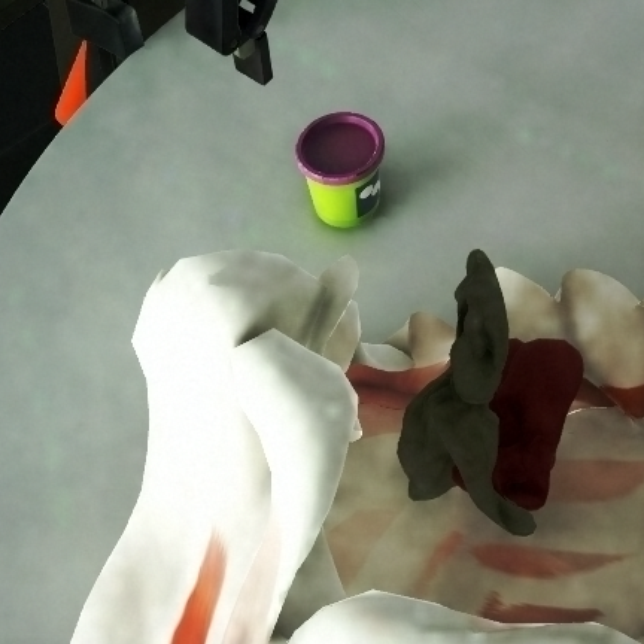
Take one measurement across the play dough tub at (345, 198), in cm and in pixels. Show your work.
Real span ≈ 3.8 cm
Edge pixels: (313, 204), (380, 193)
Span in the image = √((380 - 313)² + (204 - 193)²) = 68 px
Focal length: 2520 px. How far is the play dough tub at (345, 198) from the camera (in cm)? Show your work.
Distance from the camera = focal length · real span / span in the image = 2520 · 3.8 / 68 = 140.8 cm
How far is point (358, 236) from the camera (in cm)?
141.5
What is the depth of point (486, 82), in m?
1.481
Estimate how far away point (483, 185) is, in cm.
143.4
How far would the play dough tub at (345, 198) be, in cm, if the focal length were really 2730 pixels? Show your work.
Distance from the camera = focal length · real span / span in the image = 2730 · 3.8 / 68 = 152.6 cm
